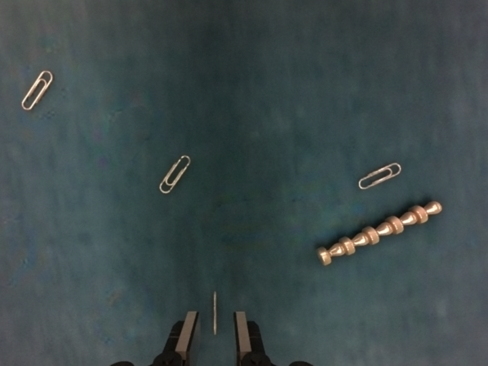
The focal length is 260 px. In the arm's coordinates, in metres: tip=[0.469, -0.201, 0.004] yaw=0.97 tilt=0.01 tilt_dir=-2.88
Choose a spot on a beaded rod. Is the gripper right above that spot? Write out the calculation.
Beaded rod: pixel (421, 213)
Going straight down, the gripper lands at: (218, 308)
Gap right in the picture ≈ 0.124 m
Gap up in the picture ≈ 0.067 m
Picture right, in the arm's axes = (cos(yaw), sin(yaw)) = (cos(0.97), sin(0.97)) = (0.565, 0.825)
Picture up, in the arm's axes = (-sin(yaw), cos(yaw)) = (-0.825, 0.565)
Move = gap right × picture right + gap up × picture up = 0.124 × (0.565, 0.825) + 0.067 × (-0.825, 0.565) = (0.015, 0.140) m
New position = tip + move = (0.469, -0.201) + (0.015, 0.140) = (0.484, -0.061) m
Distance to move = √(0.015² + 0.140²) = 0.141 m
Lined up (within 0.02 m)? 0.141 ≥ 0.02, so no
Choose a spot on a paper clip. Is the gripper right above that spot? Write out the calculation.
Paper clip: pixel (35, 83)
Going straight down, the gripper lands at: (218, 308)
Gap right in the picture ≈ -0.114 m
Gap up in the picture ≈ 0.146 m
Picture right, in the arm's axes = (cos(yaw), sin(yaw)) = (cos(0.97), sin(0.97)) = (0.565, 0.825)
Picture up, in the arm's axes = (-sin(yaw), cos(yaw)) = (-0.825, 0.565)
Move = gap right × picture right + gap up × picture up = -0.114 × (0.565, 0.825) + 0.146 × (-0.825, 0.565) = (-0.185, -0.012) m
New position = tip + move = (0.469, -0.201) + (-0.185, -0.012) = (0.284, -0.213) m
Distance to move = √((-0.185)² + (-0.012)²) = 0.185 m
Lined up (within 0.02 m)? 0.185 ≥ 0.02, so no
